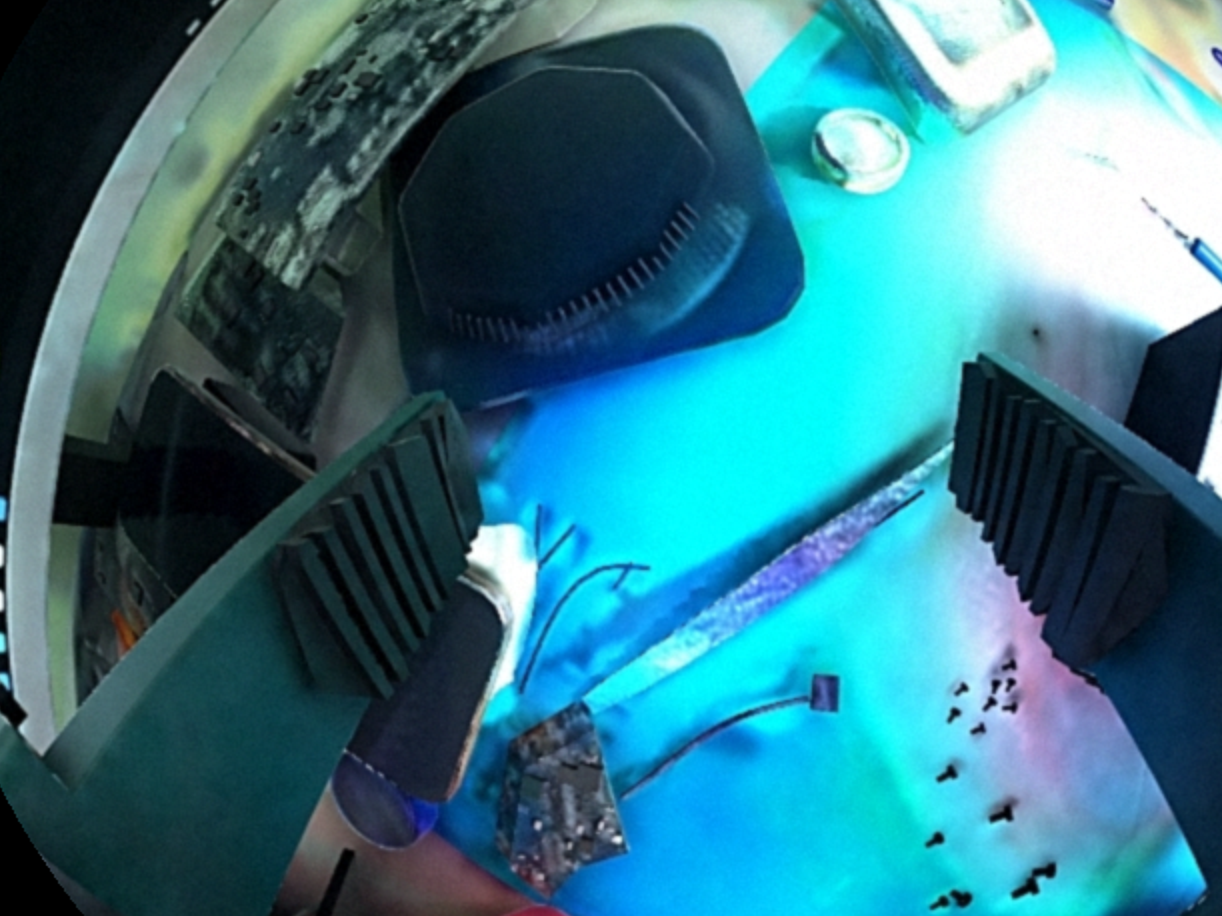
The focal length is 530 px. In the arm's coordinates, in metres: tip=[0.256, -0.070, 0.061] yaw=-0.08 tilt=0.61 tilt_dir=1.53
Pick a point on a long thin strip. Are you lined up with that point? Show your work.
Long thin strip: pixel (809, 557)
Spot straight below the gripper: (725, 477)
Error right in the picture ≈ 0.020 m
Error up in the picture ≈ -0.022 m
Picture right, in the arm's axes = (cos(yaw), sin(yaw)) = (cos(-0.08), sin(-0.08)) = (0.997, -0.080)
Picture up, in the arm's axes = (-sin(yaw), cos(yaw)) = (0.080, 0.997)
Move = error right × picture right + error up × picture up = 0.020 × (0.997, -0.080) + (-0.022) × (0.080, 0.997) = (0.018, -0.024) m
New position = tip + move = (0.256, -0.070) + (0.018, -0.024) = (0.274, -0.094) m
Distance to move = √(0.018² + (-0.024)²) = 0.030 m
Lined up (within 0.02 m)? 0.030 ≥ 0.02, so no
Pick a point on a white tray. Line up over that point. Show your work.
White tray: pixel (975, 11)
Spot straight below the gripper: (725, 477)
Error right in the picture ≈ 0.122 m
Error up in the picture ≈ 0.179 m
Picture right, in the arm's axes = (cos(yaw), sin(yaw)) = (cos(-0.08), sin(-0.08)) = (0.997, -0.080)
Picture up, in the arm's axes = (-sin(yaw), cos(yaw)) = (0.080, 0.997)
Move = error right × picture right + error up × picture up = 0.122 × (0.997, -0.080) + 0.179 × (0.080, 0.997) = (0.136, 0.169) m
New position = tip + move = (0.256, -0.070) + (0.136, 0.169) = (0.392, 0.099) m
Distance to move = √(0.136² + 0.169²) = 0.217 m
Already lined up (within 0.02 m)? 0.217 ≥ 0.02, so no
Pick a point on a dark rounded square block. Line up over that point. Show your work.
Dark rounded square block: pixel (501, 211)
Spot straight below the gripper: (725, 477)
Error right in the picture ≈ -0.058 m
Error up in the picture ≈ 0.079 m
Picture right, in the arm's axes = (cos(yaw), sin(yaw)) = (cos(-0.08), sin(-0.08)) = (0.997, -0.080)
Picture up, in the arm's axes = (-sin(yaw), cos(yaw)) = (0.080, 0.997)
Move = error right × picture right + error up × picture up = -0.058 × (0.997, -0.080) + 0.079 × (0.080, 0.997) = (-0.052, 0.083) m
New position = tip + move = (0.256, -0.070) + (-0.052, 0.083) = (0.204, 0.013) m
Distance to move = √((-0.052)² + 0.083²) = 0.098 m
Already lined up (within 0.02 m)? 0.098 ≥ 0.02, so no
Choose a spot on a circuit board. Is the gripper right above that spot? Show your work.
Circuit board: pixel (383, 53)
Spot straight below the gripper: (725, 477)
Error right in the picture ≈ -0.129 m
Error up in the picture ≈ 0.184 m
Picture right, in the arm's axes = (cos(yaw), sin(yaw)) = (cos(-0.08), sin(-0.08)) = (0.997, -0.080)
Picture up, in the arm's axes = (-sin(yaw), cos(yaw)) = (0.080, 0.997)
Move = error right × picture right + error up × picture up = -0.129 × (0.997, -0.080) + 0.184 × (0.080, 0.997) = (-0.114, 0.194) m
New position = tip + move = (0.256, -0.070) + (-0.114, 0.194) = (0.142, 0.124) m
Distance to move = √((-0.114)² + 0.194²) = 0.225 m
Lined up (within 0.02 m)? 0.225 ≥ 0.02, so no
